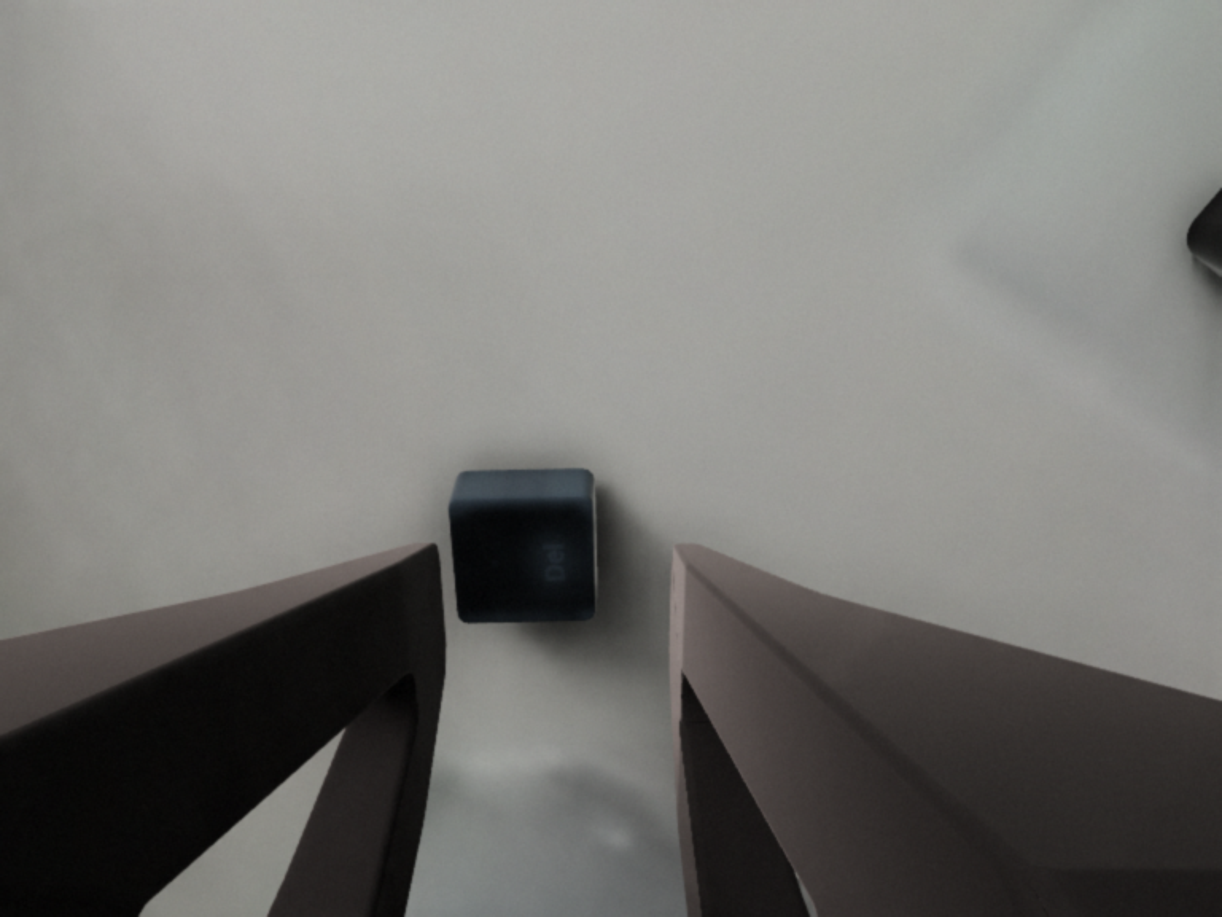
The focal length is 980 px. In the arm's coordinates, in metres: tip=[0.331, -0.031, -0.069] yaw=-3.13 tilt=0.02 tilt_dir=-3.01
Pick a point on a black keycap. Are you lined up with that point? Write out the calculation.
Black keycap: pixel (544, 515)
Spot straight below the gripper: (559, 560)
Gap right in the picture ~ -0.002 m
Gap up in the picture ~ 0.006 m
Picture right, in the arm's axes = (cos(yaw), sin(yaw)) = (cos(-3.13), sin(-3.13)) = (-1.000, -0.012)
Picture up, in the arm's axes = (-sin(yaw), cos(yaw)) = (0.012, -1.000)
Move = gap right * picture right + gap up * picture up = -0.002 * (-1.000, -0.012) + 0.006 * (0.012, -1.000) = (0.002, -0.006) m
Goal = tip + move = (0.331, -0.031) + (0.002, -0.006) = (0.333, -0.037) m
Distance to move = sqrt(0.002**2 + (-0.006)**2) = 0.006 m
Lined up (within 0.02 m)? 0.006 < 0.02, so yes
